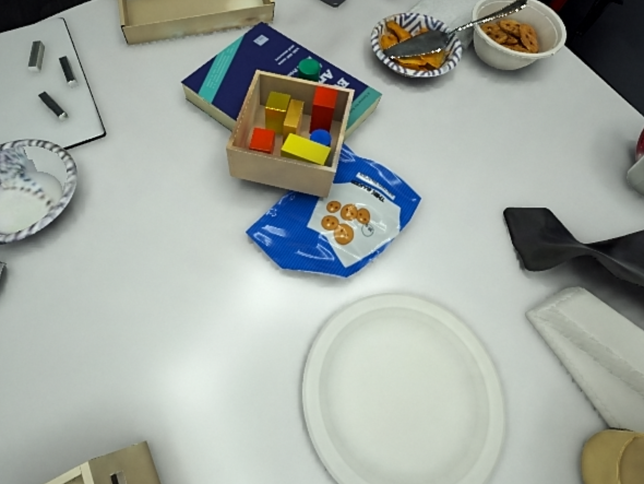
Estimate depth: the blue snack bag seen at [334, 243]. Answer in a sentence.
The distance between the lens and the blue snack bag seen at [334, 243] is 0.471 m.
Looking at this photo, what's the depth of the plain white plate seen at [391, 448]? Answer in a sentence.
The distance from the camera to the plain white plate seen at [391, 448] comes out to 0.415 m.
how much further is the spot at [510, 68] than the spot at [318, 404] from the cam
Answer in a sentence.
In this image, the spot at [510, 68] is behind the spot at [318, 404] by roughly 0.239 m.
